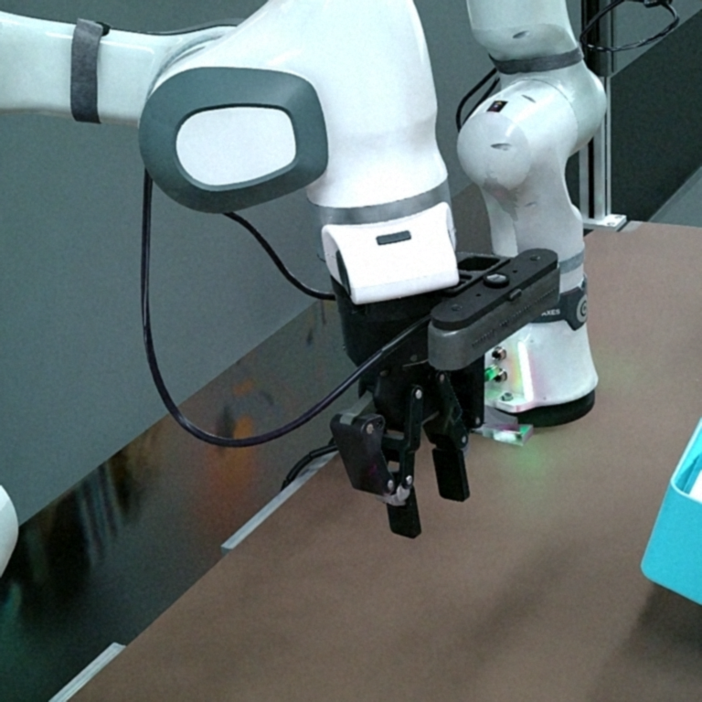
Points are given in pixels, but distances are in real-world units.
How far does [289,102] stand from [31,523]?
4.696ft

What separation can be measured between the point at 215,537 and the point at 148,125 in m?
1.790

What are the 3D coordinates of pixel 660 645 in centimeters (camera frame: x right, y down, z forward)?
(29.8, 28.4, 144.1)

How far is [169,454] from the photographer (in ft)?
8.041

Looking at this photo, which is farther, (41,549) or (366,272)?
(41,549)

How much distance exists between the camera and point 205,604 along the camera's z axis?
1572mm

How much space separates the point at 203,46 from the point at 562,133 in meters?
0.850

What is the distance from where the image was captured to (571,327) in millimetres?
1820

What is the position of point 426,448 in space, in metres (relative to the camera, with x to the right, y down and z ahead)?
(0.093, 0.119, 1.837)

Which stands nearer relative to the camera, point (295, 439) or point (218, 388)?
point (218, 388)

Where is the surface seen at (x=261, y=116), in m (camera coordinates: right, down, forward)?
(-0.051, -0.135, 0.862)

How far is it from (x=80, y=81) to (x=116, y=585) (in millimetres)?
1512

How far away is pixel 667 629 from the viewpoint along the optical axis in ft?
4.801

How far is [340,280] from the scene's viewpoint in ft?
2.977

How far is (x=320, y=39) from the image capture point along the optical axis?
0.862 meters

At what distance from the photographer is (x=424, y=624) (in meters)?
1.506

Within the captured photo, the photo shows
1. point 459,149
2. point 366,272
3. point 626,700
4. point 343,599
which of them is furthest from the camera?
point 459,149

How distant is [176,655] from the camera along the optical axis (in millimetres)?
1495

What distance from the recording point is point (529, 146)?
1.654 m

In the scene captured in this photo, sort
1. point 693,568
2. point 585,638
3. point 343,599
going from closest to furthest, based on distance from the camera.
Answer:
point 693,568 < point 585,638 < point 343,599

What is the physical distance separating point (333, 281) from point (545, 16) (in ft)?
2.724

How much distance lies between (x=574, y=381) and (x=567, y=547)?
29.3cm

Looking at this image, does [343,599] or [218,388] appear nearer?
[343,599]
